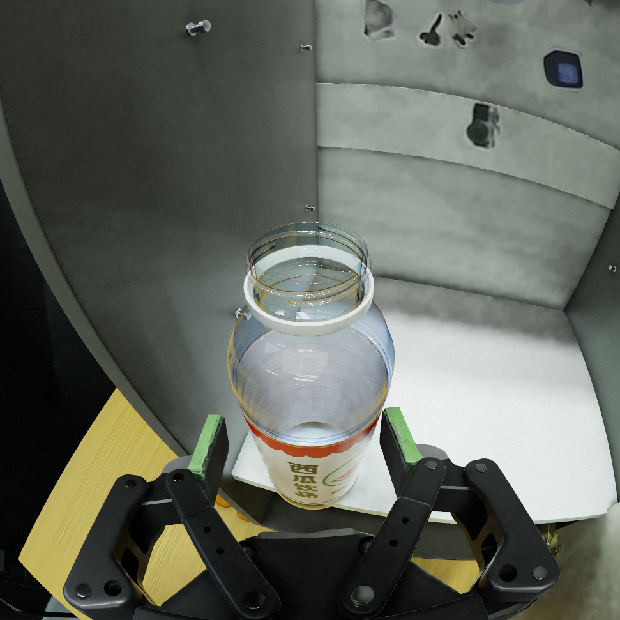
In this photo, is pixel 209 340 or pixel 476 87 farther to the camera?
pixel 476 87

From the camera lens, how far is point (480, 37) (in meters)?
0.18

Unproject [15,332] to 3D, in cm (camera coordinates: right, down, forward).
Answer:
(-86.9, 6.9, 63.0)

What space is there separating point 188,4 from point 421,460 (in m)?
0.20

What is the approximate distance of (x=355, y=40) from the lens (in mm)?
222

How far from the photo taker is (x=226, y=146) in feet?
0.47

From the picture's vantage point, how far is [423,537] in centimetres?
32.1

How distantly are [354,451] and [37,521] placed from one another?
755mm

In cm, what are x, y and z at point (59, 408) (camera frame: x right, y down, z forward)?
(-89.2, 35.7, 82.4)

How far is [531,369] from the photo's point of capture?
280 millimetres

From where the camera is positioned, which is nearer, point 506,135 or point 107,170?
point 107,170

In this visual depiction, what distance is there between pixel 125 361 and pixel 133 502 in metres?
0.05

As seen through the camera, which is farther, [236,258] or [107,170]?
[236,258]

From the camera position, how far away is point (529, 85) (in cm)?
19.7

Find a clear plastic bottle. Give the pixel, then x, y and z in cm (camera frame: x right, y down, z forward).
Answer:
(319, 389), at (0.3, 2.3, 9.0)

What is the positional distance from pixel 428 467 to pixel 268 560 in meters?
0.06

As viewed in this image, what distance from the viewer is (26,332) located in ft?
2.20

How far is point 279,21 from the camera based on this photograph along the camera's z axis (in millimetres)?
152
